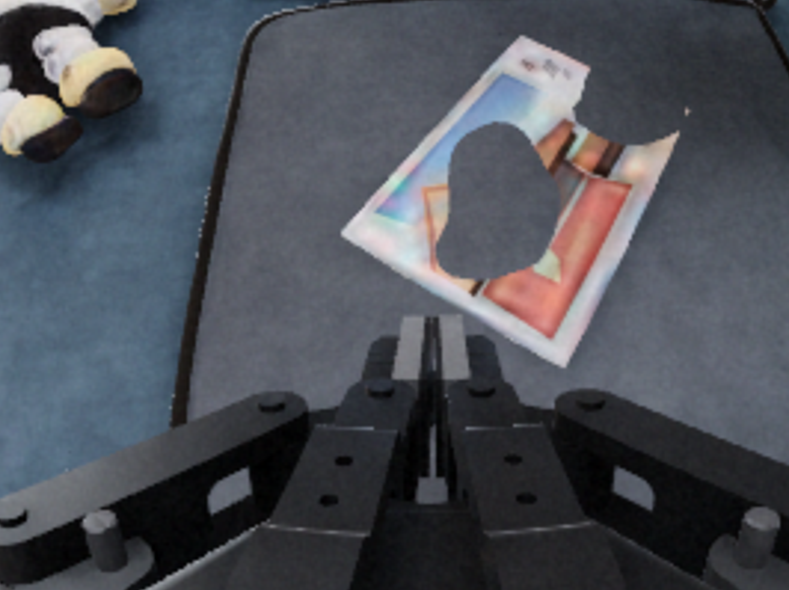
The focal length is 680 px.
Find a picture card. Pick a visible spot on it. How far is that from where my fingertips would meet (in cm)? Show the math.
Where the fingertips would meet: at (432, 366), depth: about 15.4 cm
Picture card: at (520, 93), depth: about 29.9 cm
Ahead = object depth - fingertip depth = 29.9 - 15.4 = 14.5 cm
Right of the fingertips: about 3.8 cm
Down from the fingertips: about -9.2 cm
Distance = sqrt(ahead^2 + right^2 + down^2) = sqrt(14.5^2 + 3.8^2 + (-9.2)^2) = 17.6 cm
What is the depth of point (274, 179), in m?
0.271
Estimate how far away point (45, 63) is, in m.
0.267
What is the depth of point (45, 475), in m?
0.205
